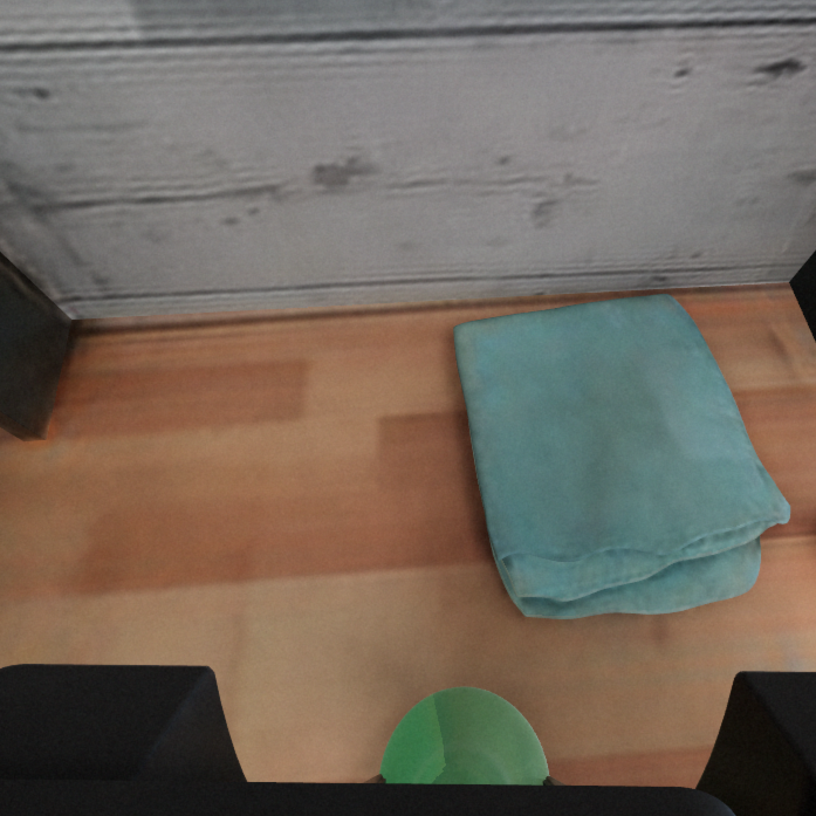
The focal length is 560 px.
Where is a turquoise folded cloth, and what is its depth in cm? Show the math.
Position in the image: (628, 417)
Edge pixels: (599, 301), (655, 614)
Apparent span = √((655 − 599)² + (614 − 301)²) = 318 px
Real span ≈ 12.3 cm
Depth = focal length × real span / apparent span = 560 × 12.3 / 318 = 21.7 cm
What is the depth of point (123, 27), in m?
0.142
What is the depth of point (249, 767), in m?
0.168
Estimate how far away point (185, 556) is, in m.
0.198
